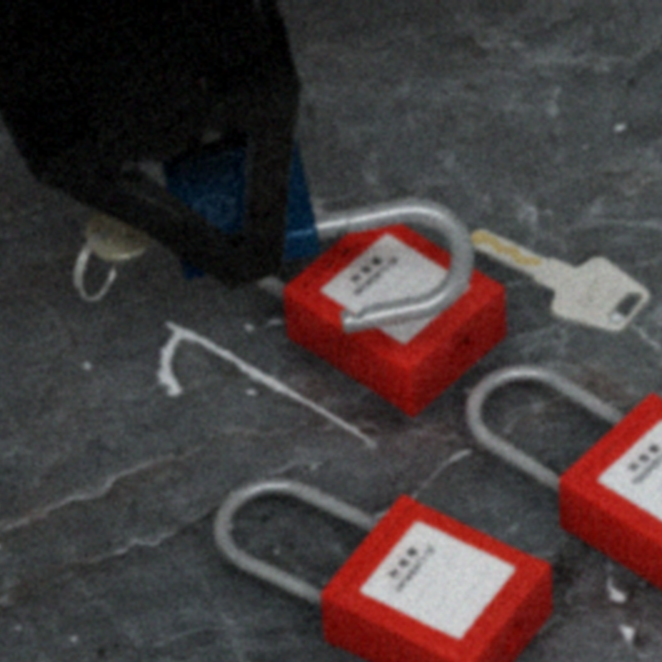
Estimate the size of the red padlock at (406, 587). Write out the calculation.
Actual span ≈ 8.8 cm
Opposite edges: (225, 500), (526, 645)
Apparent span = √((526 − 225)² + (645 − 500)²) = 334 px
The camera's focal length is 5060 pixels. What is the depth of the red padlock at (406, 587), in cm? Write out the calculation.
Distance from the camera = focal length × actual span ÷ apparent span = 5060 × 8.8 ÷ 334 = 133.3 cm
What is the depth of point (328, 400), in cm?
132.4
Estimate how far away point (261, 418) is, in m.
1.320
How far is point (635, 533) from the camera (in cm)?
127.0
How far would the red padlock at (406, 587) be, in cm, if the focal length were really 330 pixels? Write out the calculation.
Distance from the camera = focal length × actual span ÷ apparent span = 330 × 8.8 ÷ 334 = 8.7 cm
